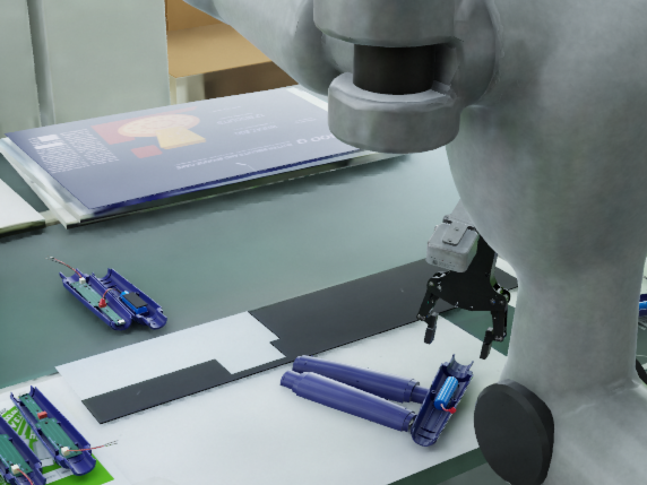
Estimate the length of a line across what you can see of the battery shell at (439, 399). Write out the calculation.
Physical span ≈ 3.4 cm
Opposite edges: (427, 393), (455, 407)
Span in the image = √((455 - 427)² + (407 - 393)²) = 31 px
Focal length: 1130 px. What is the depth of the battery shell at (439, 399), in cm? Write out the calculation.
Depth = focal length × physical span / span in the image = 1130 × 3.4 / 31 = 123.9 cm
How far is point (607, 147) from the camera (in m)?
0.852
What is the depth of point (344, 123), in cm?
80.3
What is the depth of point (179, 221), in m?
1.707
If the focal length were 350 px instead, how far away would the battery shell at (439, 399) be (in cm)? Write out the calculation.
Depth = focal length × physical span / span in the image = 350 × 3.4 / 31 = 38.4 cm
